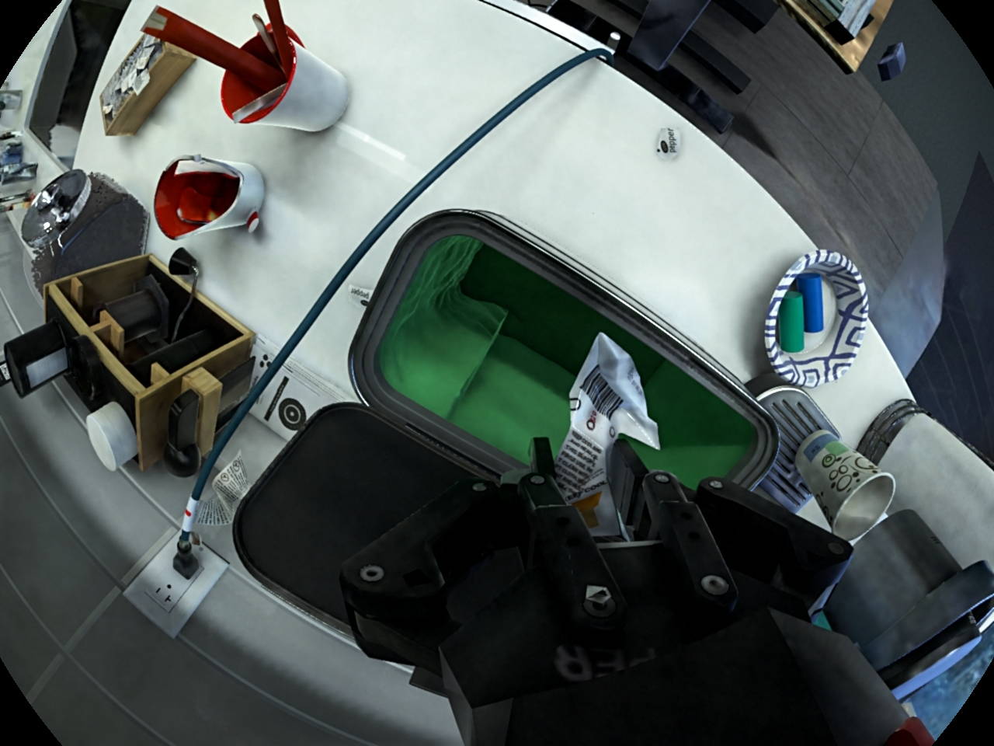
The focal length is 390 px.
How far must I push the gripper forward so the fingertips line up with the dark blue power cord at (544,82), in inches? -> Around 6.4 in to go.
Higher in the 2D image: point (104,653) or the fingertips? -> The fingertips are higher in the 2D image.
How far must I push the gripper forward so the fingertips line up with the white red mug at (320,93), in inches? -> Around 6.5 in to go.
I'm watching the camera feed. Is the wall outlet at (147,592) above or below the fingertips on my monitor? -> In the photo, the wall outlet at (147,592) is below the fingertips.
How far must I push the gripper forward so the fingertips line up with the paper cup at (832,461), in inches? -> Around 5.0 in to go.
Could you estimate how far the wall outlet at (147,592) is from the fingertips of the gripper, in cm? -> Estimated at 42.1 cm.
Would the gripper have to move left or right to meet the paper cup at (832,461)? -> Hmm, right.
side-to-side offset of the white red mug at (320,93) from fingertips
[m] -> That's 0.204 m to the left.
